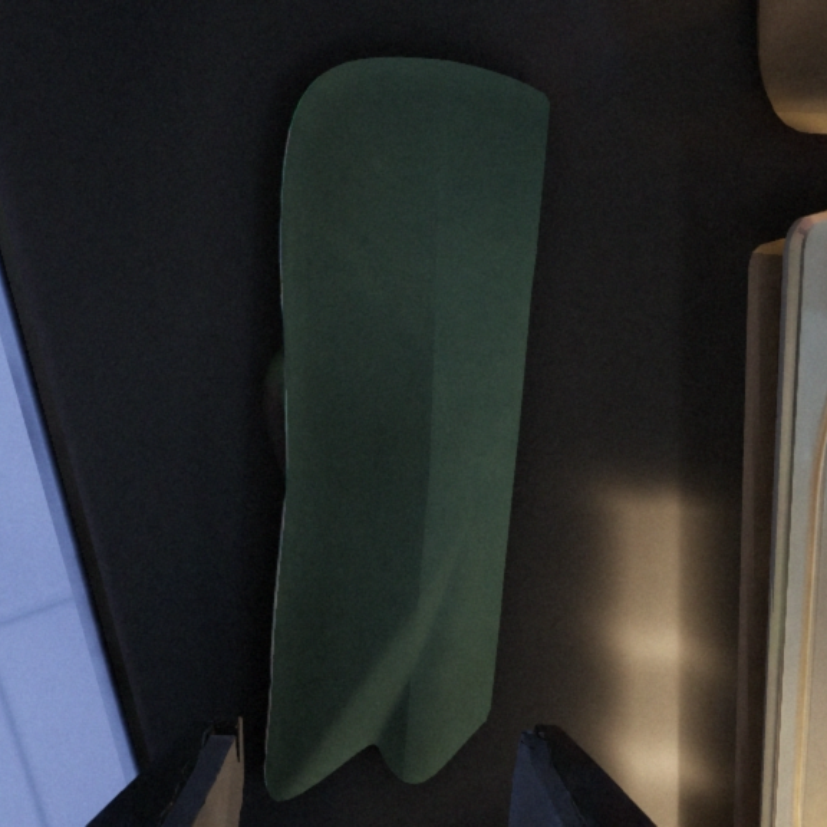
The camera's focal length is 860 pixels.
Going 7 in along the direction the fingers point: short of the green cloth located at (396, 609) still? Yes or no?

No

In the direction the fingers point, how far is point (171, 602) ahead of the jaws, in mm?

101 mm

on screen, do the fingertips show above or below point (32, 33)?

Below

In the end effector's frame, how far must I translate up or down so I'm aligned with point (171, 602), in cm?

5.0 cm down

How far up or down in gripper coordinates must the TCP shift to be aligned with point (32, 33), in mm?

75 mm up

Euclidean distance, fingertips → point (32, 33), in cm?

14.7 cm

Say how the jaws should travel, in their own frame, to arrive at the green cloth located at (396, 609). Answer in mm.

3 mm to the right, 63 mm down, 118 mm forward

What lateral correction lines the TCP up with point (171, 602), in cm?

5.2 cm to the left

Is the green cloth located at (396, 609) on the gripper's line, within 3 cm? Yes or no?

No

